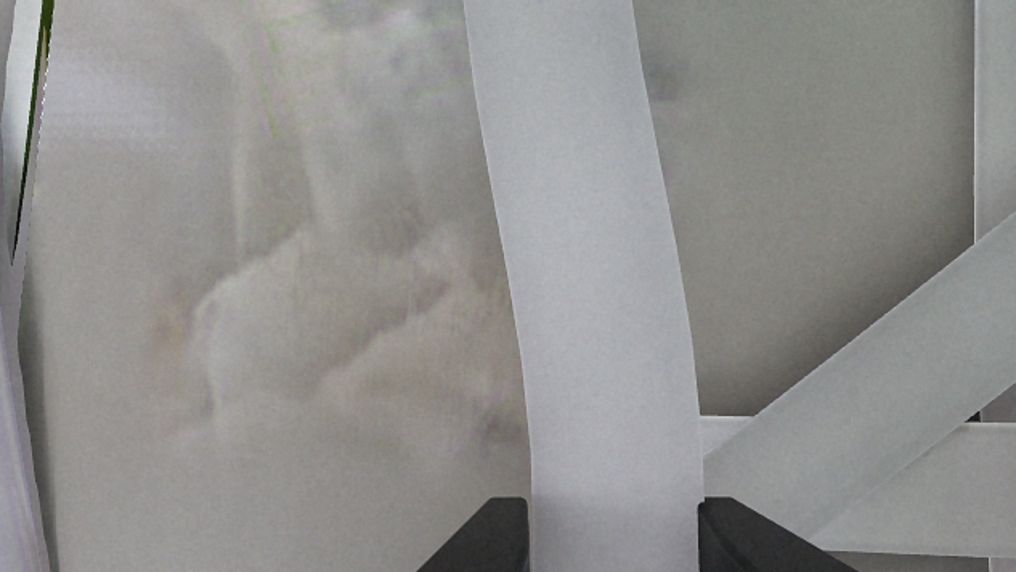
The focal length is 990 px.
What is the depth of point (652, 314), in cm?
10.6
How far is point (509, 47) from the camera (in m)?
0.111
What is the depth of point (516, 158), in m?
0.110
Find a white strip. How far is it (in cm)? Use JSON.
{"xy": [623, 469], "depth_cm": 10.5}
